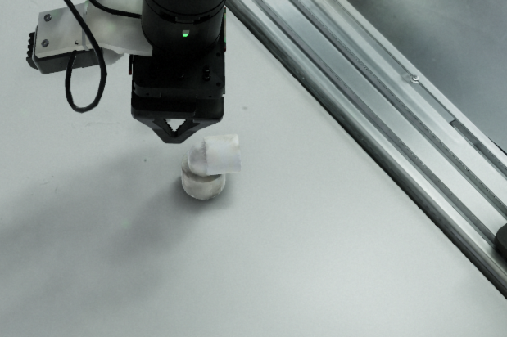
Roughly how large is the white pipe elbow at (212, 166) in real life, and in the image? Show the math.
True size ~ 5.4 cm
Edge pixels: (181, 169), (241, 164)
Size in the image = sqrt((241 - 181)**2 + (169 - 164)**2) = 60 px
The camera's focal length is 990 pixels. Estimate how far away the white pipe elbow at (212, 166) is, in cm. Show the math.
Distance from the camera = focal length * true size / size in the image = 990 * 5.4 / 60 = 89.1 cm
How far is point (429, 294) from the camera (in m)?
0.842
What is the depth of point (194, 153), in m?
0.828
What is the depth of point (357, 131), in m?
0.934
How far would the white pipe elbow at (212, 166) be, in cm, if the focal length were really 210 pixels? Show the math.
Distance from the camera = focal length * true size / size in the image = 210 * 5.4 / 60 = 18.9 cm
